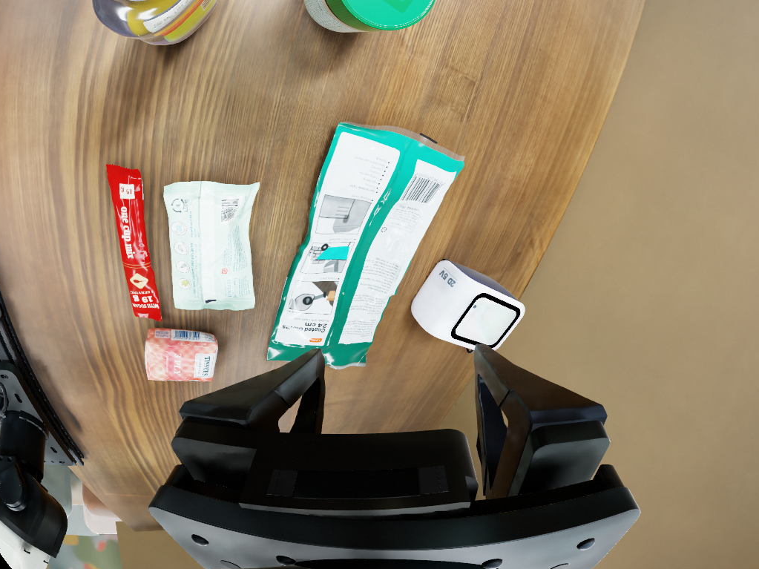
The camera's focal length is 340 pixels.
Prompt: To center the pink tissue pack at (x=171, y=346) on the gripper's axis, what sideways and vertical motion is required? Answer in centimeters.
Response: Move 22.1 cm left and 7.5 cm down.

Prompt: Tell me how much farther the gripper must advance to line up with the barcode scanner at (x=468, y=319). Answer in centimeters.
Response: 28.3 cm or so.

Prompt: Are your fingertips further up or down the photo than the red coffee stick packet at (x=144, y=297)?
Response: The fingertips are further down in the photo.

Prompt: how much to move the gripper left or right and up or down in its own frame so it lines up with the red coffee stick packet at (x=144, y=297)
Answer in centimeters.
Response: It's 23.3 cm left and 2.1 cm down in the gripper's frame.

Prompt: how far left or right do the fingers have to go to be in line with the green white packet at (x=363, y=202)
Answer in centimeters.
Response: 3.6 cm left or so.

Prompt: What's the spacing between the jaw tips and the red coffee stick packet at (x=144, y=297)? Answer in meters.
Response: Looks like 0.254 m.

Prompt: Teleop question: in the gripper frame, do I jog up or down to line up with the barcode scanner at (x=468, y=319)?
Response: Go down.

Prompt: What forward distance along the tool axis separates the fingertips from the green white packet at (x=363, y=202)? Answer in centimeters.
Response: That'd be 19.0 cm.

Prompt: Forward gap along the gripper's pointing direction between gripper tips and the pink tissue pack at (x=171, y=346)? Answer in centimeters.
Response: 10.4 cm or so.

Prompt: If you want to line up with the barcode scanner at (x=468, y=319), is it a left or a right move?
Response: Right, I think.

